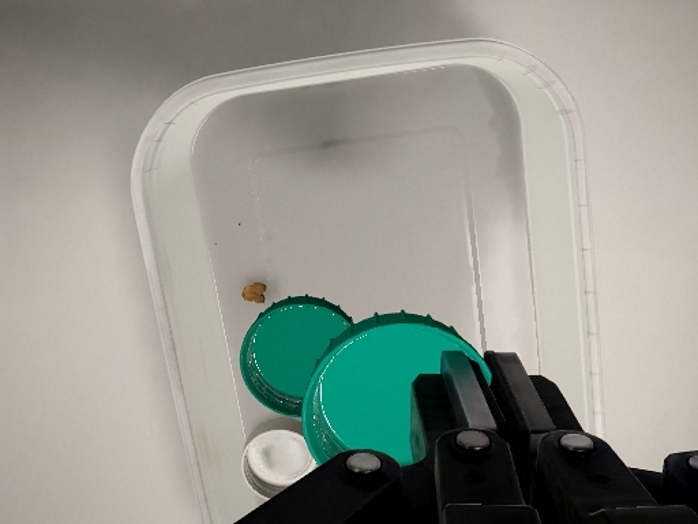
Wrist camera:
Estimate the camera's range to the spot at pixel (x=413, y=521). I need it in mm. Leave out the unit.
115

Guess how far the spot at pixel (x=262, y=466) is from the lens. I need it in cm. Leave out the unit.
27

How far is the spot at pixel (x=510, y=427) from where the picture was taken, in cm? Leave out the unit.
14

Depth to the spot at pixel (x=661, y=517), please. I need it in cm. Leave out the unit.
10

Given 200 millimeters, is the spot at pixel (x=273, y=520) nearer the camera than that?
yes

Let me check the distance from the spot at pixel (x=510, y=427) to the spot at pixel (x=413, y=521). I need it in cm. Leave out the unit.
3

